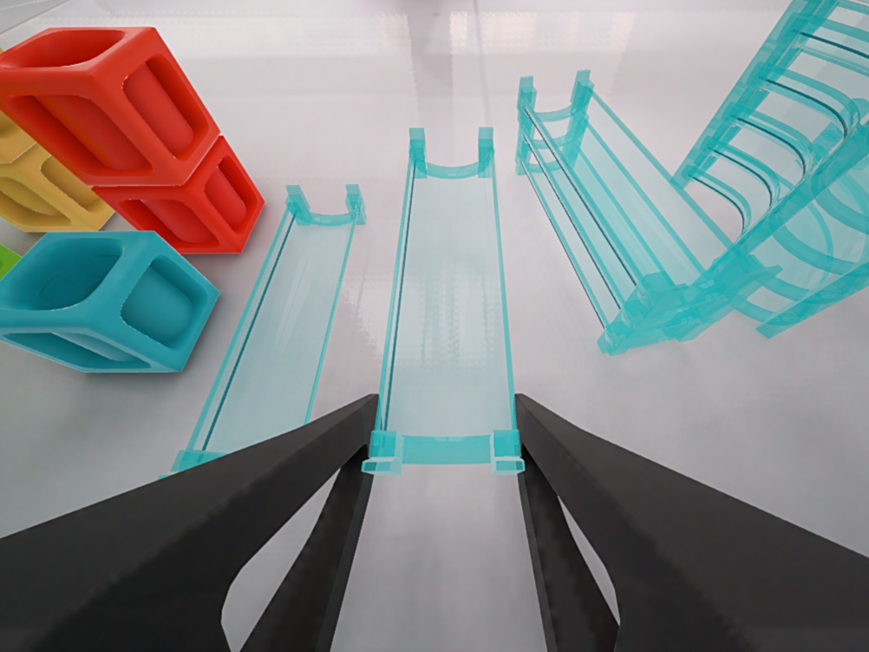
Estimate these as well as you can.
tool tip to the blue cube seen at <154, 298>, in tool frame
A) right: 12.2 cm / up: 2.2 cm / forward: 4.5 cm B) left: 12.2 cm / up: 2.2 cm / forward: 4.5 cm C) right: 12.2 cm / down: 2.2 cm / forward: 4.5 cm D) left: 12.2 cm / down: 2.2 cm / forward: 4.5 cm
B
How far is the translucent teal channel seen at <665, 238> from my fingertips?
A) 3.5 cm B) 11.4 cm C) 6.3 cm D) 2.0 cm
B
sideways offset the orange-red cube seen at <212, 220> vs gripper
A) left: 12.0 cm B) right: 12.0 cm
A
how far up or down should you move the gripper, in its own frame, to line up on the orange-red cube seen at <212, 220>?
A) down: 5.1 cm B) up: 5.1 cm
B
